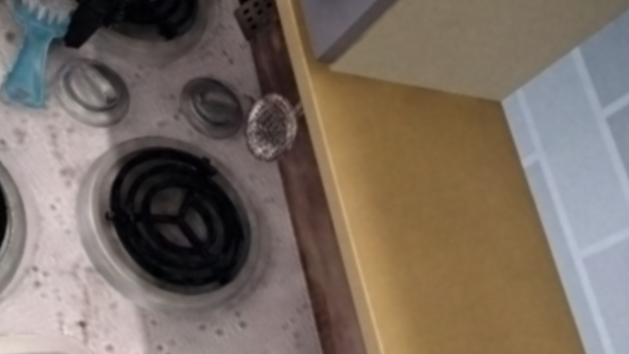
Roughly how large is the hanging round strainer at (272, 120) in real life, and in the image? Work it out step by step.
Actual size: about 4.8 cm
Edges: (258, 160), (282, 95)
Size in pixels = sqrt((282 - 258)^2 + (160 - 95)^2) = 69 px
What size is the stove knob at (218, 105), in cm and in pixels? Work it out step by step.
Actual size: about 3.6 cm
Edges: (193, 93), (235, 114)
Size in pixels = sqrt((235 - 193)^2 + (114 - 93)^2) = 47 px
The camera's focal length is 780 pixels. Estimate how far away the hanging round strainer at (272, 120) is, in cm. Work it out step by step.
Distance = focal length * actual size / size in pixels = 780 * 4.8 / 69 = 54.3 cm
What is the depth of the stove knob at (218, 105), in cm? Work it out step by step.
Distance = focal length * actual size / size in pixels = 780 * 3.6 / 47 = 59.7 cm
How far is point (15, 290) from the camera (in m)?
0.470
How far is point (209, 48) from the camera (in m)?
0.637
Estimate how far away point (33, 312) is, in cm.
47.1
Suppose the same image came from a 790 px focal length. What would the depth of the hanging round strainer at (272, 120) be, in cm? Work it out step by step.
Distance = focal length * actual size / size in pixels = 790 * 4.8 / 69 = 55.0 cm
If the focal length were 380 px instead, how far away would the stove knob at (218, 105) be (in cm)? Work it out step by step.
Distance = focal length * actual size / size in pixels = 380 * 3.6 / 47 = 29.1 cm
